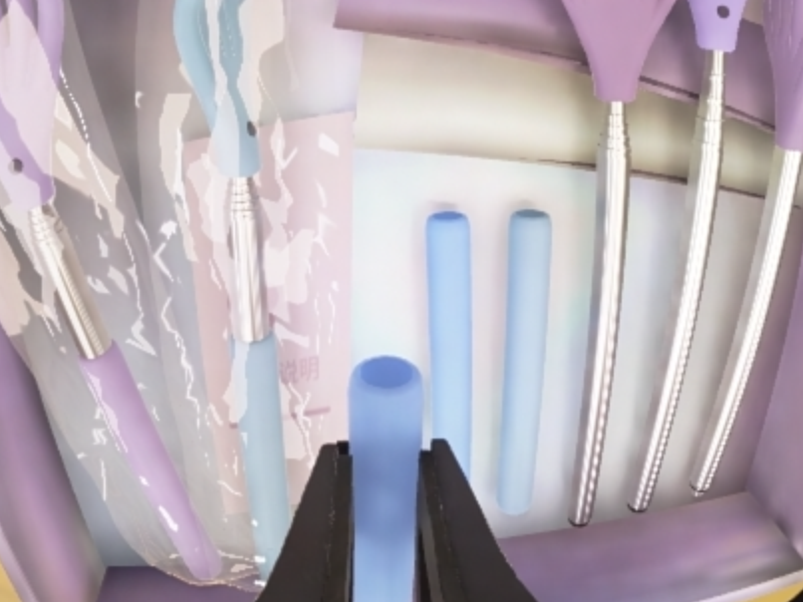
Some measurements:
Distance from the claw tips to the packed lilac scratcher @ (32, 206) is estimated at 9.6 centimetres.
Moving straight along its axis, the tool tip reaches the level of the packed back scratcher @ (198, 96) after 6.3 centimetres.
The packed back scratcher @ (198, 96) is positioned to the gripper's left.
